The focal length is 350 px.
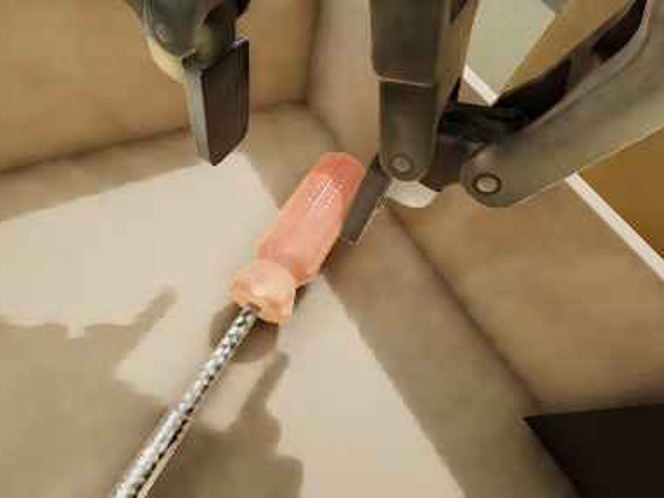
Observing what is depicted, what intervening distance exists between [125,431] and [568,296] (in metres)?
0.18

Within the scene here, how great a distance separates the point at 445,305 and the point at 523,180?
12.8cm

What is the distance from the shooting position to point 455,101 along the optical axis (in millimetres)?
85

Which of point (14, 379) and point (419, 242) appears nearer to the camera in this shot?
point (14, 379)

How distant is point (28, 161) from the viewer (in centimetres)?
17.6

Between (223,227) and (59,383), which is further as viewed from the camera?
(223,227)

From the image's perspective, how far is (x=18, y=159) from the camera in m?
0.17

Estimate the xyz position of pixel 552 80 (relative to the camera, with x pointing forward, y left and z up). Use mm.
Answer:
(72, -47, 36)

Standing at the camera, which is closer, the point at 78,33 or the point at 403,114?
the point at 403,114

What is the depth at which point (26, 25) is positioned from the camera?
13.4cm

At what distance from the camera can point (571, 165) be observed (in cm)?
6.1

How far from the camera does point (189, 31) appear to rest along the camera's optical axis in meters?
0.08

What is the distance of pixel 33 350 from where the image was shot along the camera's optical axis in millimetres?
141

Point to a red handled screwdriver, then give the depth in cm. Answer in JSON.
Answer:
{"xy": [282, 261], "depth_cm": 14.9}

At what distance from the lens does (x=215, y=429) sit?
0.456ft

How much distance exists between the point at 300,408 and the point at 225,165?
0.14m

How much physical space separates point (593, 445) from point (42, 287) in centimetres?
23.5

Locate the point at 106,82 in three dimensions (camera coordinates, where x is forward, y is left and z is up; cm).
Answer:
(16.4, 10.2, 7.6)
